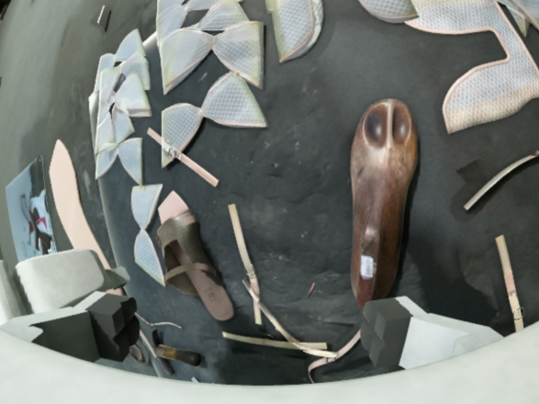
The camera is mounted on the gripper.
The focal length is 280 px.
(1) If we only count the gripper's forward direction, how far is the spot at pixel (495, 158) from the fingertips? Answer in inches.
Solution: That'd be 6.8 inches.
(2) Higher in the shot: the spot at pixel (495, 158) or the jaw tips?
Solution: In the shot, the spot at pixel (495, 158) appears higher than the jaw tips.
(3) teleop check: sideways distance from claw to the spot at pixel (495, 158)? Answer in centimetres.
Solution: 29.7 centimetres to the right to line up with the spot at pixel (495, 158).
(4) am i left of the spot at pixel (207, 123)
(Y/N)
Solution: N
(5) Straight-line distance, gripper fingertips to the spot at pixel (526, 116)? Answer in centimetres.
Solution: About 39.4 centimetres from the spot at pixel (526, 116).
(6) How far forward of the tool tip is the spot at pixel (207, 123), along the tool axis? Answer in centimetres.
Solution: 37.1 centimetres from the fingertips.
